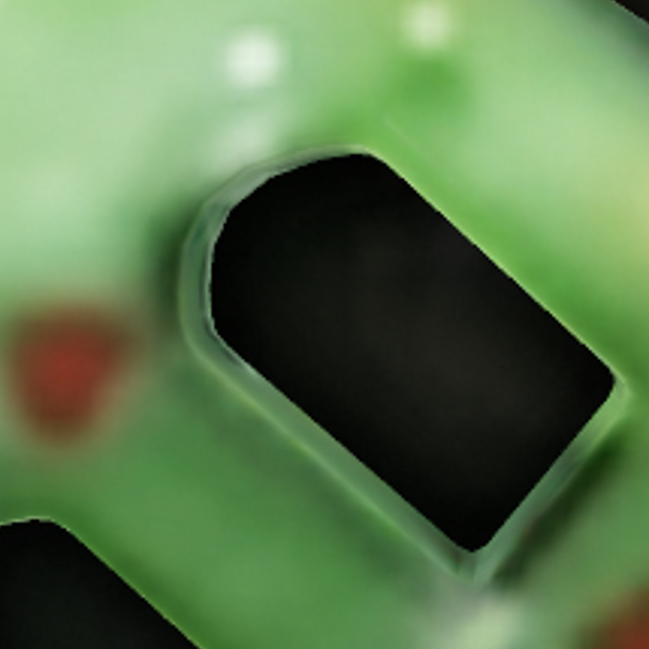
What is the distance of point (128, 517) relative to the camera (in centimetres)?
7.0

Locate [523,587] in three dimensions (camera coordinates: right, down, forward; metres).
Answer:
(0.008, 0.010, 0.069)

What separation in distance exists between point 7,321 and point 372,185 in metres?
0.025

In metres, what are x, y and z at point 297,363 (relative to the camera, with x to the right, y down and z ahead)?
(-0.001, 0.002, 0.090)

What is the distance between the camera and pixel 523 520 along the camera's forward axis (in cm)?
7.3

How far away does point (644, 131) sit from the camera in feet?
0.222

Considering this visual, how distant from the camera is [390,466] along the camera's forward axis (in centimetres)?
8.9

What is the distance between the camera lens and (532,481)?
0.089m

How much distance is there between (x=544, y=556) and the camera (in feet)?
0.226

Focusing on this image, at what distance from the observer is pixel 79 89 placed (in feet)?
0.228

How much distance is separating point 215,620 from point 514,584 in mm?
11

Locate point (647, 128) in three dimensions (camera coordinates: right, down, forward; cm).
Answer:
(1.2, -0.7, 6.8)

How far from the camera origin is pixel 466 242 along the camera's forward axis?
8.9 centimetres

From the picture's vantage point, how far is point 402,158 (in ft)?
0.226
